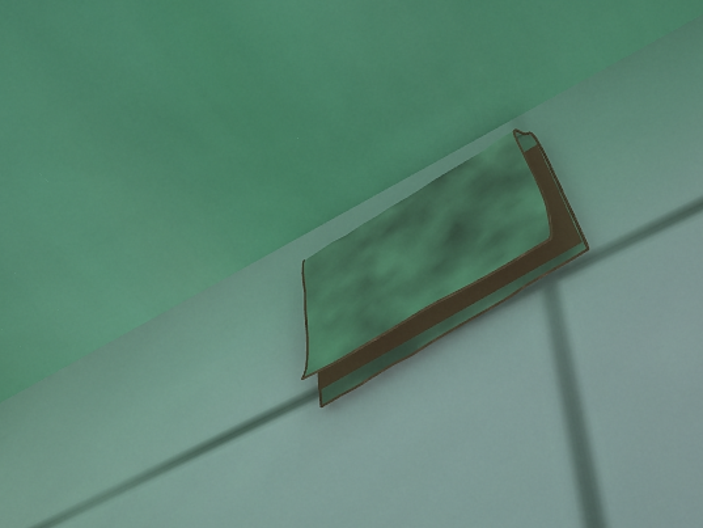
The depth of the folded green sheet at pixel (x=352, y=291) is 23.6 cm.
The spot at pixel (x=314, y=367) is at a depth of 22.1 cm.
The spot at pixel (x=359, y=264) and the folded green sheet at pixel (x=352, y=291) are 0.9 cm apart.
Relative to the spot at pixel (x=407, y=329), the spot at pixel (x=368, y=226) is further back by 3.4 cm.
The spot at pixel (x=375, y=325) is at a depth of 21.9 cm.
From where the picture was taken, the spot at pixel (x=458, y=198) is about 23.6 cm away.
The spot at pixel (x=355, y=312) lies at roughly 22.9 cm from the camera.
